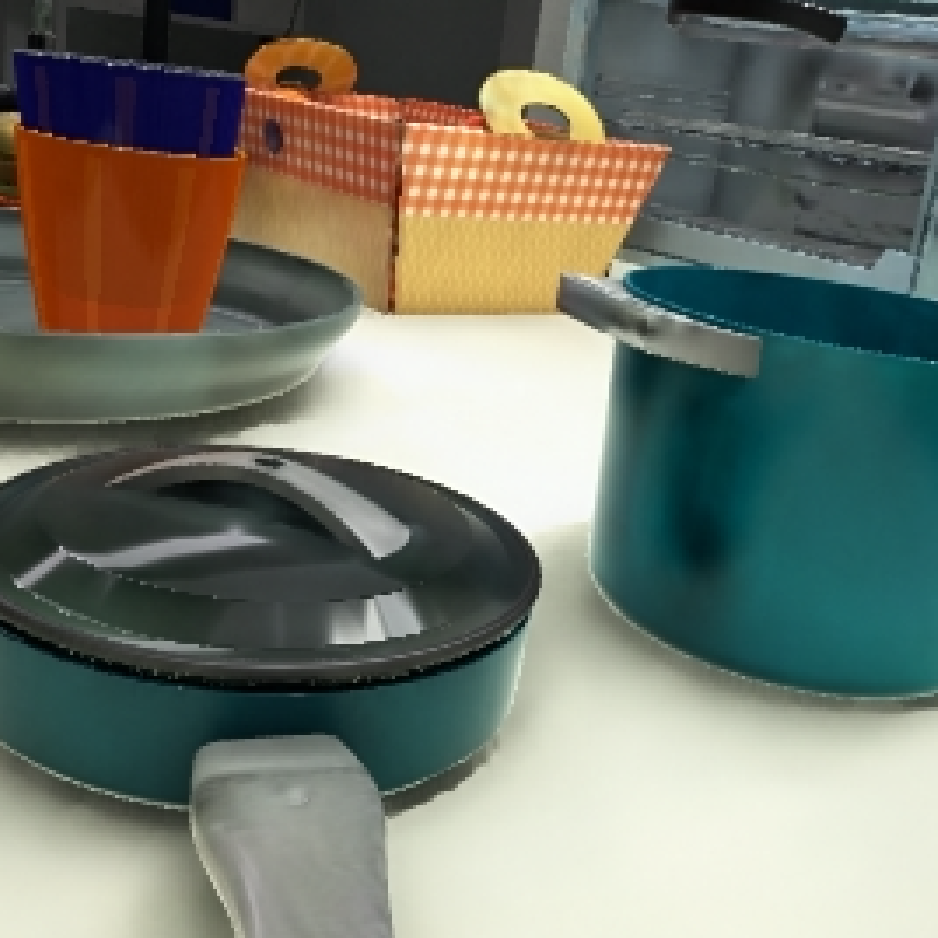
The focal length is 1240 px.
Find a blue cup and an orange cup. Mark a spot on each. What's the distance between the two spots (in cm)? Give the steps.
Blue cup: at (124, 96), depth: about 39.6 cm
Orange cup: at (78, 215), depth: about 40.8 cm
Difference across the image: about 4.0 cm
Depth difference = 40.8 - 39.6 = 1.2 cm
Total distance = sqrt(difference across the image^2 + depth difference^2) = sqrt(4.0^2 + 1.2^2) = 4.2 cm
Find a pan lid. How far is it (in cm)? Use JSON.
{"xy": [365, 561], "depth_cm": 22.7}
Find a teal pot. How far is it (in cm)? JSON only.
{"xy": [799, 418], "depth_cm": 26.3}
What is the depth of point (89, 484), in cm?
24.6
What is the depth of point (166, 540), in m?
0.223
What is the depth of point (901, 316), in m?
0.356
